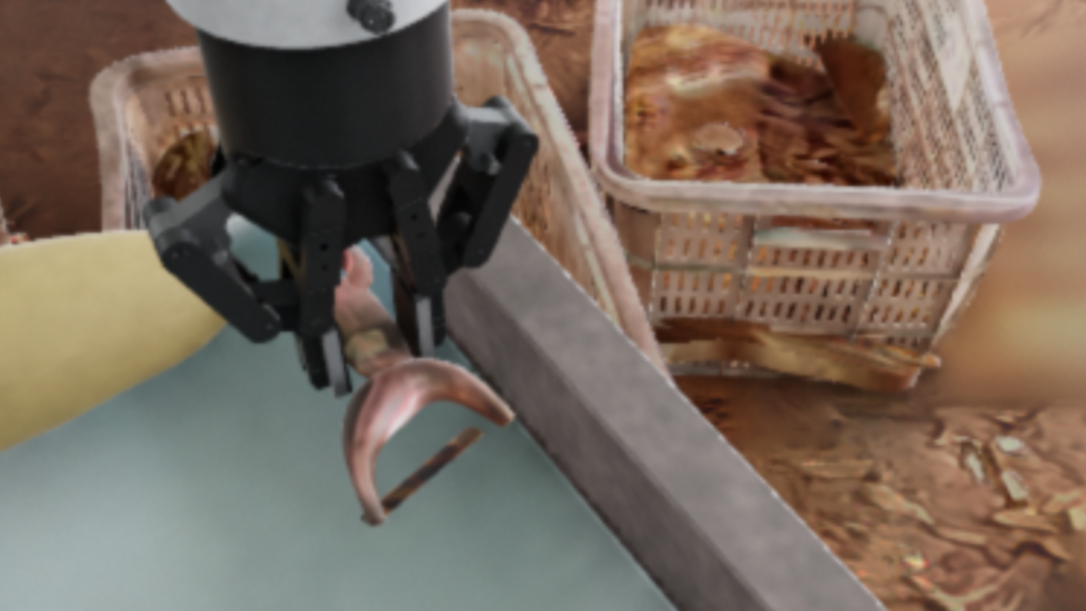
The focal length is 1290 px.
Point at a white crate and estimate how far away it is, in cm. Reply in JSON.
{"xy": [950, 74], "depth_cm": 126.4}
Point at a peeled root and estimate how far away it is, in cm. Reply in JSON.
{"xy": [48, 312], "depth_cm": 50.2}
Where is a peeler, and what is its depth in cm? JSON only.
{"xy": [377, 400], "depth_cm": 46.2}
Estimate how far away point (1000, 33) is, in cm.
165.9
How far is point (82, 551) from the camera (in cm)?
51.4
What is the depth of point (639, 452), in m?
0.492
